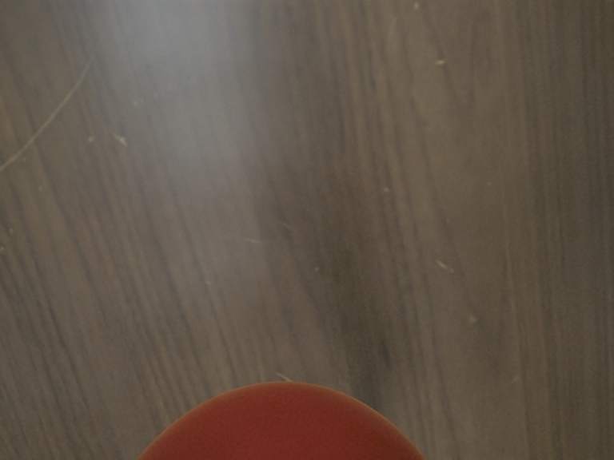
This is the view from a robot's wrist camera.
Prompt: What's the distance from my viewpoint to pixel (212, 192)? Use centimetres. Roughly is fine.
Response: Somewhere near 18 centimetres.

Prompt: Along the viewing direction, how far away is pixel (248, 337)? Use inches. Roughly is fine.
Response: Maybe 8 inches.

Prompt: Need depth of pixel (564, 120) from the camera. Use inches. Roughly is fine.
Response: Around 7 inches.

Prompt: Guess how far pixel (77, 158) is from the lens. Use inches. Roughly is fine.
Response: Looks like 7 inches.

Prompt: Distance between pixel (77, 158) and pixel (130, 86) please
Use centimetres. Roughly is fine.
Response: That's roughly 4 centimetres.

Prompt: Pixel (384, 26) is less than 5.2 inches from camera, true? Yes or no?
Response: No.

